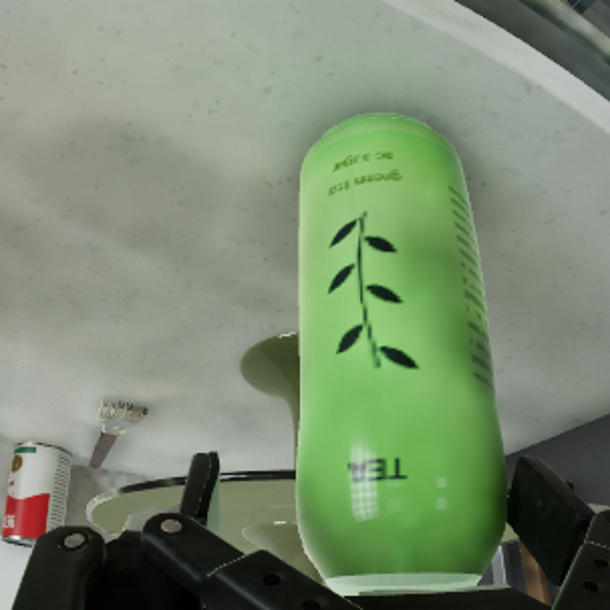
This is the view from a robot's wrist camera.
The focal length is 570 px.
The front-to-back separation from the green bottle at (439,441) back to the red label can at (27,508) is 385 millimeters.
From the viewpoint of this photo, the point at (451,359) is 158 millimeters away.
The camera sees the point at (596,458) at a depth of 473 millimeters.
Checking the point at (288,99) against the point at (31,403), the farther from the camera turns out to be the point at (31,403).
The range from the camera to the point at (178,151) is 235 millimeters.
